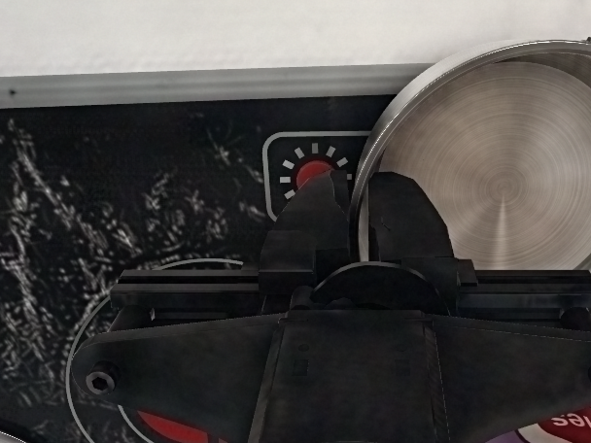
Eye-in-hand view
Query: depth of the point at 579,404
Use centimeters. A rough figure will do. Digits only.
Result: 13
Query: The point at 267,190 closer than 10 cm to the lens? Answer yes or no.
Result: No
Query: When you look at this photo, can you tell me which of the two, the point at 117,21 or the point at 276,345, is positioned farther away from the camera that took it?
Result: point at 117,21
